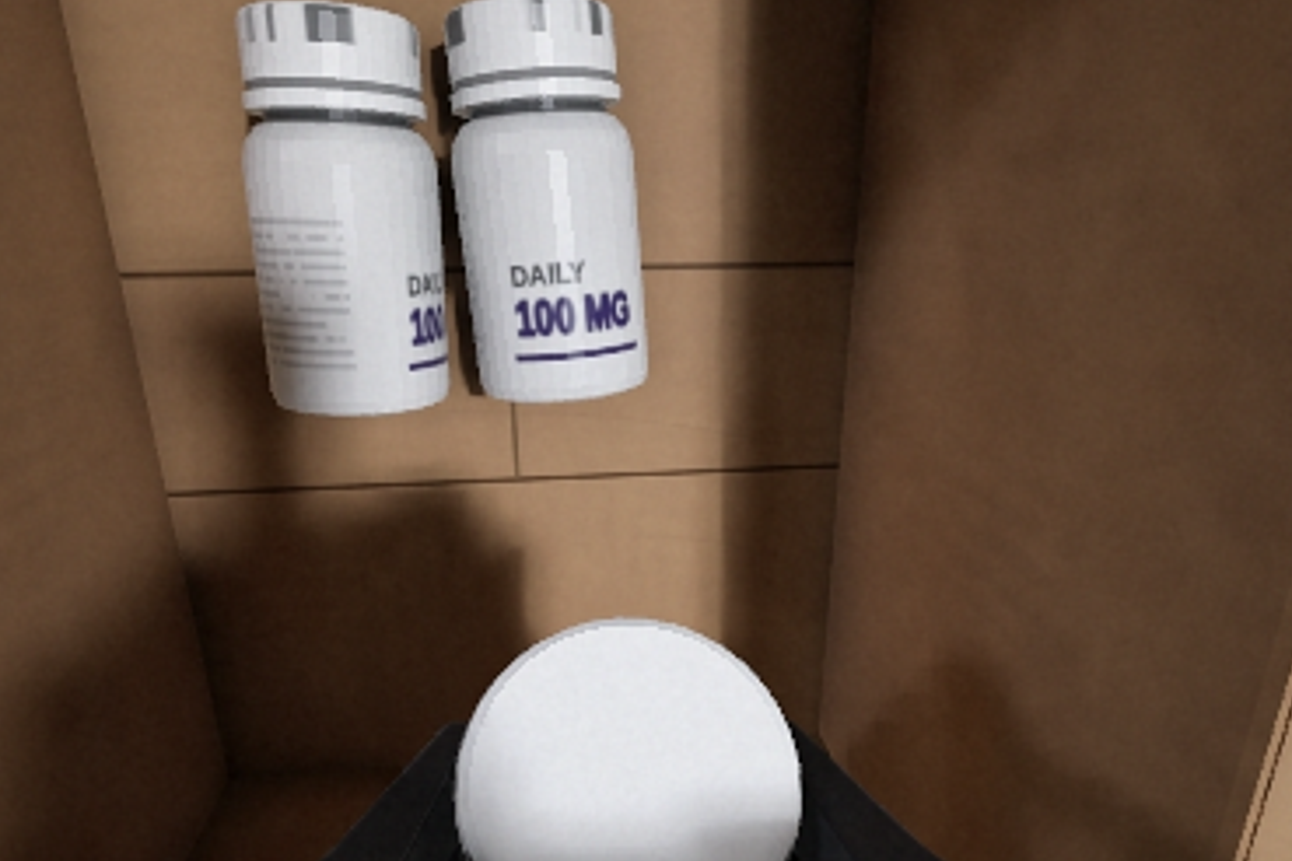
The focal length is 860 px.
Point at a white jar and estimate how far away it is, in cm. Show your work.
Location: (547, 201)
Edge pixels: (536, 95), (564, 401)
Size in pixels = sqrt((564 - 536)^2 + (401 - 95)^2) = 307 px
Physical size ≈ 6.0 cm
Distance from the camera = focal length * physical size / size in pixels = 860 * 6.0 / 307 = 16.8 cm
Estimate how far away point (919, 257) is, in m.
0.183
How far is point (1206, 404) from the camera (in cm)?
10.6
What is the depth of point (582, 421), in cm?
22.7
